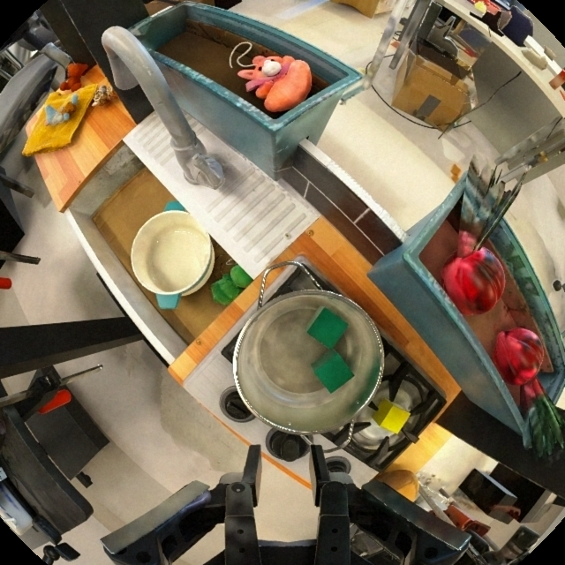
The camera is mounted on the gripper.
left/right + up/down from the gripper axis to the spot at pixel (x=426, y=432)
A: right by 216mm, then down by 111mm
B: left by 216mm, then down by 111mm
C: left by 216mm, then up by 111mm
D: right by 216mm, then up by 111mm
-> A
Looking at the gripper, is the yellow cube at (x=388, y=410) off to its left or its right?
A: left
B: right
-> B
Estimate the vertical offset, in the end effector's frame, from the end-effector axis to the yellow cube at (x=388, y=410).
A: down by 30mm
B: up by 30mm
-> A
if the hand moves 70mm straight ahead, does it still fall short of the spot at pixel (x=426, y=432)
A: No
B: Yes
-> B
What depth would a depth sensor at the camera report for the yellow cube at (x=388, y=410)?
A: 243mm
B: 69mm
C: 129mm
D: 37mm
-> A
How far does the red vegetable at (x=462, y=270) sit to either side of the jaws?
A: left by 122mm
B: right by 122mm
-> B
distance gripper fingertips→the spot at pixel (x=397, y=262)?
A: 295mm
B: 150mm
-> B
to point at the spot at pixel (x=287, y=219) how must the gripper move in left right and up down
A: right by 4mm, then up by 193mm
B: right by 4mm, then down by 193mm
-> A
